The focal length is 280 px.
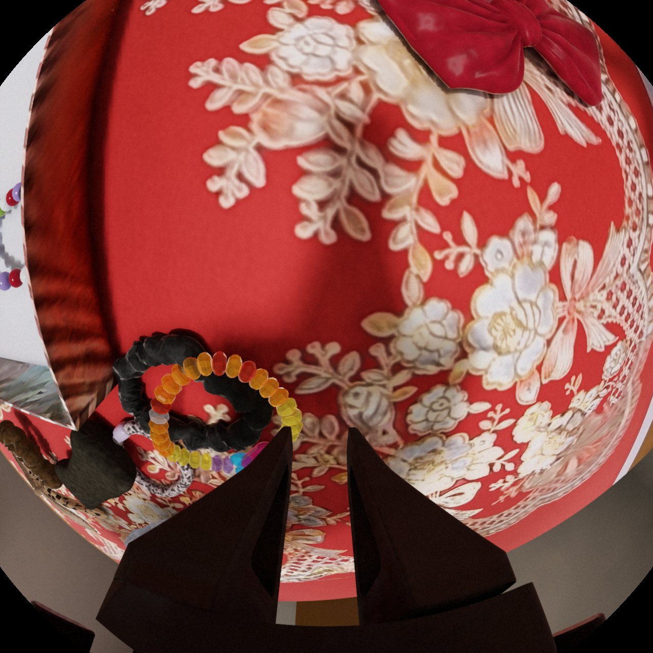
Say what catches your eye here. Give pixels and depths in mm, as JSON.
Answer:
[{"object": "dark elongated block", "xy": [102, 467], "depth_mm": 102}, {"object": "spotted hair accessory", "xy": [52, 482], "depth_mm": 129}, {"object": "grey patterned hair tie", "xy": [151, 485], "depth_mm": 135}, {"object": "orange bead bracelet", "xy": [160, 408], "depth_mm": 90}]

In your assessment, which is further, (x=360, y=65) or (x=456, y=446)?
(x=456, y=446)

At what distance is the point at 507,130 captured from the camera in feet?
0.23

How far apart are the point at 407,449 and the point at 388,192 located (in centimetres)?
11.3

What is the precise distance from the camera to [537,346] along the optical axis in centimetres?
10.3

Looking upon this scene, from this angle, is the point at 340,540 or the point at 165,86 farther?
the point at 340,540

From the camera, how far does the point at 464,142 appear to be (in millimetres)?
74

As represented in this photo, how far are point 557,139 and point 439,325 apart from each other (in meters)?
0.10

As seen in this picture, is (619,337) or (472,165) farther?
(619,337)

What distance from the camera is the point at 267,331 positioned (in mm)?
100

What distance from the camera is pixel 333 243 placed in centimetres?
8.9

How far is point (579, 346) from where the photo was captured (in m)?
0.10

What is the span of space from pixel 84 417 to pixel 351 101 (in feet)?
0.50

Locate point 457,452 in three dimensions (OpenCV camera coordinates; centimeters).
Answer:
(6.9, 6.6, 12.5)

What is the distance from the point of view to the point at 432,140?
0.07 metres

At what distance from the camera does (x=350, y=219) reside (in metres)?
0.09

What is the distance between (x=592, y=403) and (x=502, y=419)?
0.08 m

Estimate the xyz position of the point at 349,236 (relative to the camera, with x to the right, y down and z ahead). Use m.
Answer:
(0.008, -0.029, 0.088)
